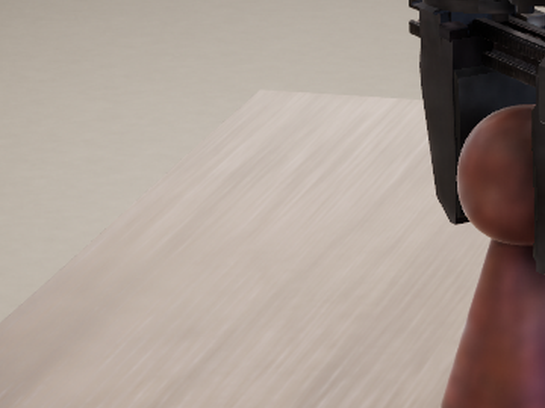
Input: Is the distance from the camera to the surface at 152,336 greater than the distance to the surface at 305,142? Answer in JSON.
Output: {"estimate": false}
Input: Is the distance from the camera to the surface at 291,259 greater than the distance to the surface at 460,77? Answer in JSON.
Output: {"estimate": true}
Input: Is the distance from the camera to the surface at 348,212 greater than the distance to the surface at 170,352? Answer in JSON.
Output: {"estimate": true}
Input: What's the depth of the surface at 414,321 in this frame? (in millimeters) Answer in JSON.
Output: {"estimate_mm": 828}
